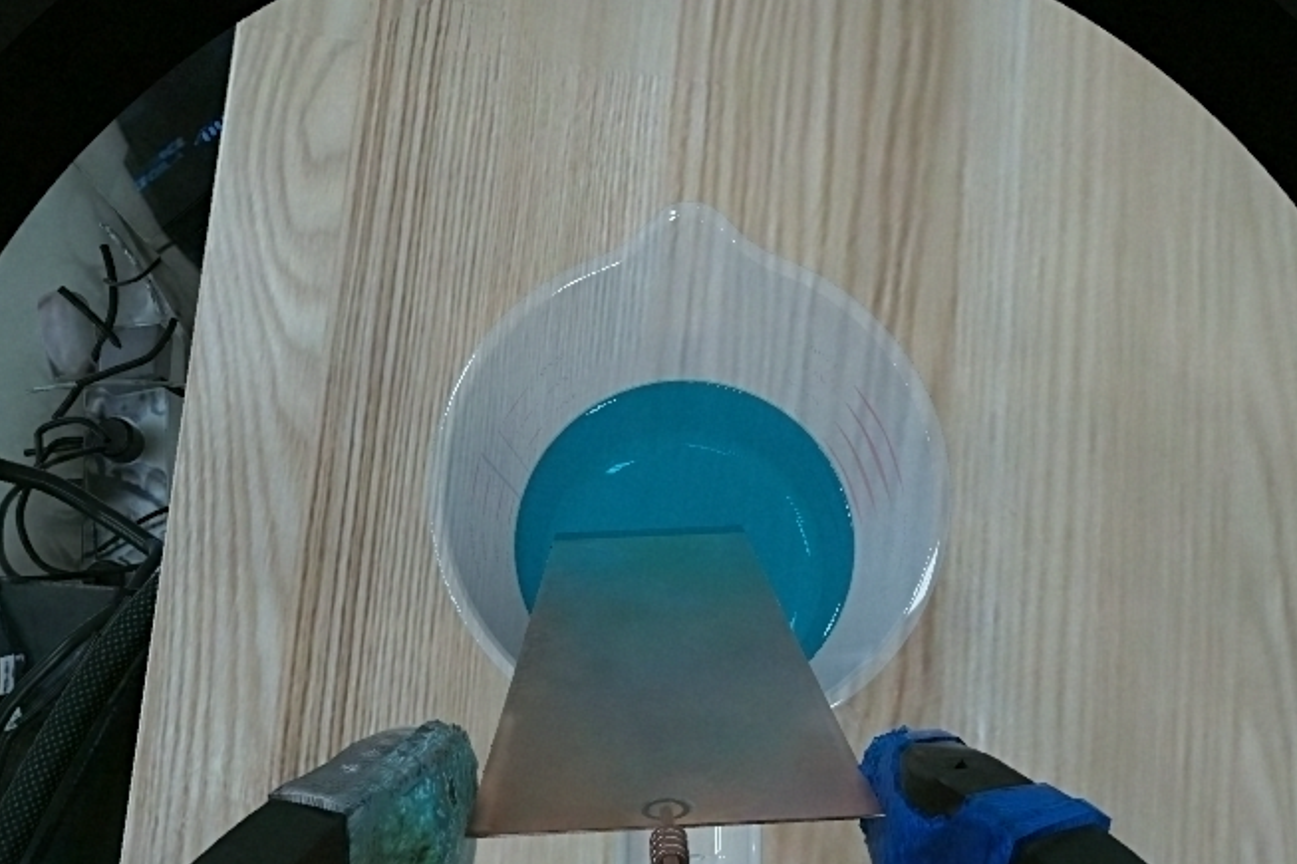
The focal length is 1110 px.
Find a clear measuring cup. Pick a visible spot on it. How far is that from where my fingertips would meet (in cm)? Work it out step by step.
Where the fingertips would meet: pixel (671, 726), depth ≈ 13.3 cm
Clear measuring cup: pixel (849, 501), depth ≈ 25.3 cm
Forward = object depth - fingertip depth = 25.3 - 13.3 = 12.0 cm
Right of the fingertips ≈ 4.1 cm
Down from the fingertips ≈ -3.7 cm
Total distance = √(forward² + right² + down²) = √(12.0² + 4.1² + (-3.7)²) = 13.2 cm
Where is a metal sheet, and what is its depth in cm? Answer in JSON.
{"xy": [668, 718], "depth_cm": 14.5}
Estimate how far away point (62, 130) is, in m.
0.015
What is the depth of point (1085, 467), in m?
0.292
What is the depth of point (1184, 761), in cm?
28.0
